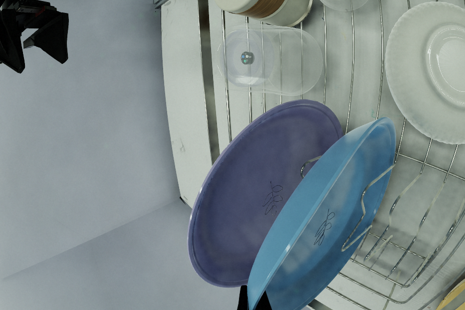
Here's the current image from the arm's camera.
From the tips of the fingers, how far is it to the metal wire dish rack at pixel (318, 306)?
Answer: 15.8cm.
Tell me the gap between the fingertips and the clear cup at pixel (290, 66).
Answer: 17.7cm.
